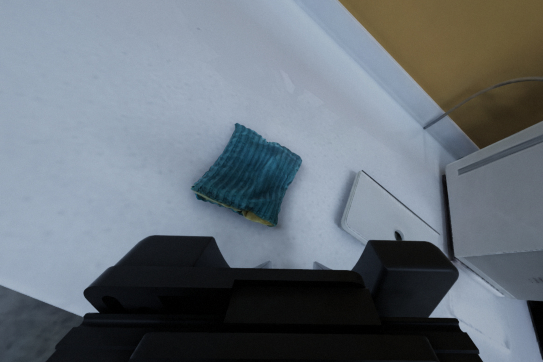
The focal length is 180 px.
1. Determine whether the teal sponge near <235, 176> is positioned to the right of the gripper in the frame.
No.
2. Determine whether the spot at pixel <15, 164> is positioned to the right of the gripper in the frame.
No.
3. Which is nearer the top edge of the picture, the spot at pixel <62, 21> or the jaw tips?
The spot at pixel <62, 21>.
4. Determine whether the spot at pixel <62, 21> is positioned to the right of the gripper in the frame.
No.
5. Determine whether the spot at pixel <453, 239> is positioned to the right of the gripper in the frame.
Yes.
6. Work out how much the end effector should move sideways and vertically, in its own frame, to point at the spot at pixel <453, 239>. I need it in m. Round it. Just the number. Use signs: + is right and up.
[0.29, -0.11]
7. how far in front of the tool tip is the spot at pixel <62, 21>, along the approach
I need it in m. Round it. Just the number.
0.13
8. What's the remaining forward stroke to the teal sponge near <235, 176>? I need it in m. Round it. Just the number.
0.06
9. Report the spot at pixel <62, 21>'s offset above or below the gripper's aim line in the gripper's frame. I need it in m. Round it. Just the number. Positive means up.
0.18
